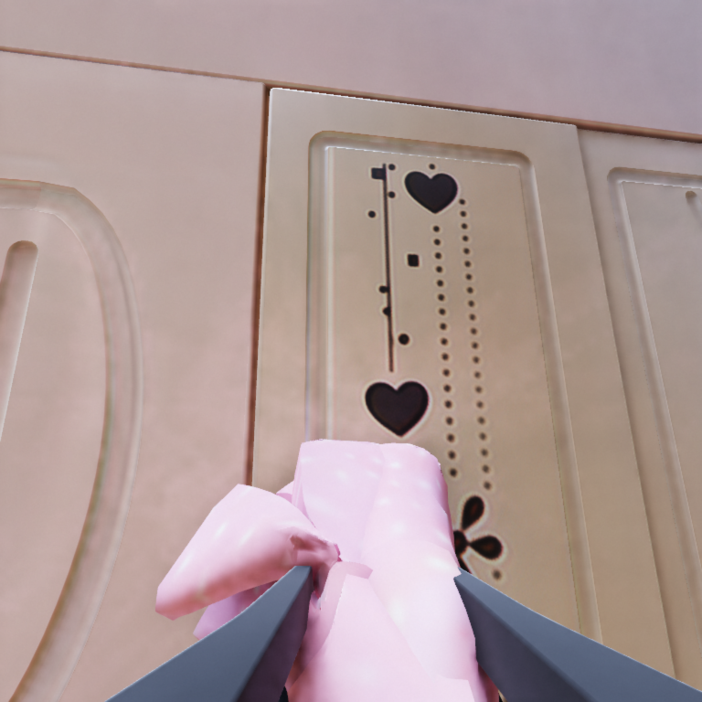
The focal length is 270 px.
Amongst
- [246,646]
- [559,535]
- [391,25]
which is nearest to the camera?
[246,646]

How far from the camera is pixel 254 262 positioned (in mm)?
147

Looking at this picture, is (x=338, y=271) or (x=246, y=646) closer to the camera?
(x=246, y=646)

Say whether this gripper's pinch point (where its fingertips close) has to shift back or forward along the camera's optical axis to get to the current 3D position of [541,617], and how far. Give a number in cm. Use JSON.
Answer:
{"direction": "back", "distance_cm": 3.1}

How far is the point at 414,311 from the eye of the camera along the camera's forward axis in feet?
0.501

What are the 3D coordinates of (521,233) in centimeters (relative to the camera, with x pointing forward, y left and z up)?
(17.0, -10.6, 7.3)

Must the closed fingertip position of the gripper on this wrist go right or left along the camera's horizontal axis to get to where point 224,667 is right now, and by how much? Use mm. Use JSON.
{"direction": "left", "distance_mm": 20}

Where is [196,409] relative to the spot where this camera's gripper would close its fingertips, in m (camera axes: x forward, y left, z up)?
(0.059, 0.080, 0.032)

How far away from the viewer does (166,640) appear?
4.46 inches

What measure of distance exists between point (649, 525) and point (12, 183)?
1.260 ft

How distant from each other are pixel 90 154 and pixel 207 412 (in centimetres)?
15.2

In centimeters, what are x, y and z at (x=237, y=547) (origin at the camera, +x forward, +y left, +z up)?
(6.8, 2.8, -4.8)

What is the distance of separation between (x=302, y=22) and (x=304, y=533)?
0.282 metres

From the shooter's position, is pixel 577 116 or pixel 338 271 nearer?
pixel 338 271

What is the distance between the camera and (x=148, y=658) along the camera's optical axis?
0.112 m

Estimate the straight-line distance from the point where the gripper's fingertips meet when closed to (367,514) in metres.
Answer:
0.016

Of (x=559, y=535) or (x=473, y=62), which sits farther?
(x=473, y=62)

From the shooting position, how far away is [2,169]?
13.9 centimetres

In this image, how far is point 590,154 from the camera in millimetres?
193

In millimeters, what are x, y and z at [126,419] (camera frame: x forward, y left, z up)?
(128, 105, -32)

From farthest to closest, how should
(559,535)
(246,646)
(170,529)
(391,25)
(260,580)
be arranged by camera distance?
(391,25)
(559,535)
(170,529)
(260,580)
(246,646)

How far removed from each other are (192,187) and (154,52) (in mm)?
92

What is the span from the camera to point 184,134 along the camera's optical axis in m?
0.155

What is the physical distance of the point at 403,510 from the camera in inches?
2.94

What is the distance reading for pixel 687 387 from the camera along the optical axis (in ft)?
0.559

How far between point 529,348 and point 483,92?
178 mm

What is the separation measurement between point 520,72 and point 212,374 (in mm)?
288
